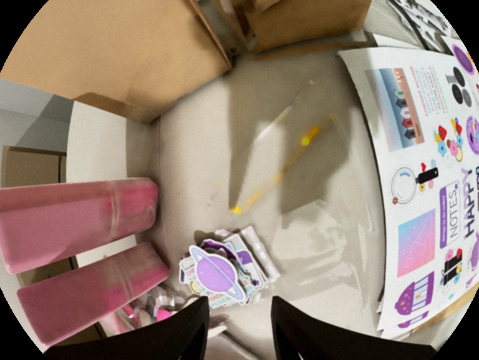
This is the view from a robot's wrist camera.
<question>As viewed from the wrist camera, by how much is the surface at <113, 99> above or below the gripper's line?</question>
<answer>up 115mm</answer>
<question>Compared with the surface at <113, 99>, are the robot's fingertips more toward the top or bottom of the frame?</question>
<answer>bottom</answer>
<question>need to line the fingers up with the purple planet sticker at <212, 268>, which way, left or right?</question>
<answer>left</answer>
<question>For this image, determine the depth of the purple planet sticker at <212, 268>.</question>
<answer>113mm</answer>
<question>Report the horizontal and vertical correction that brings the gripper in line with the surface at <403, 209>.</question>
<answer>right 105mm, then up 45mm</answer>
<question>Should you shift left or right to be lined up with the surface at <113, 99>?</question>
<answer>left</answer>
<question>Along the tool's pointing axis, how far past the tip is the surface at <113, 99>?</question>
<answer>16mm</answer>
